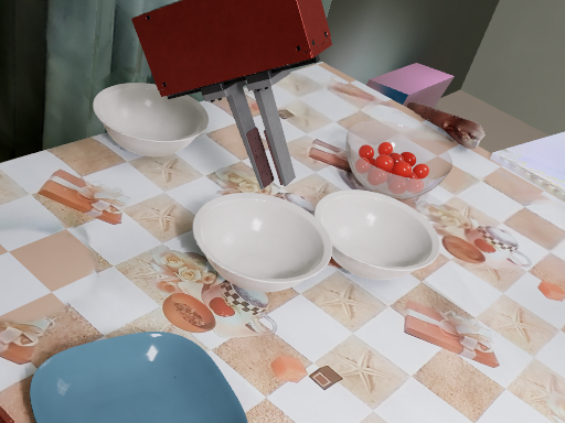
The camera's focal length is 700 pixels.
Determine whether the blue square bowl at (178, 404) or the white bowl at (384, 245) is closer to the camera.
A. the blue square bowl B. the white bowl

A

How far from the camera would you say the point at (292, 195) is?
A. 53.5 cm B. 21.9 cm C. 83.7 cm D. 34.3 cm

C

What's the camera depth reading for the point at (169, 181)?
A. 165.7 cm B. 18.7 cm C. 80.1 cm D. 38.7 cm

C

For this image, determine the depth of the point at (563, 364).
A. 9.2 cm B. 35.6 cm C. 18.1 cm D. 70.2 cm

D

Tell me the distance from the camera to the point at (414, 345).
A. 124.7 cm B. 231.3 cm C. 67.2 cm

C

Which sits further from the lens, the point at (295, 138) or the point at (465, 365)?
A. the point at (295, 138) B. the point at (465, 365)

A

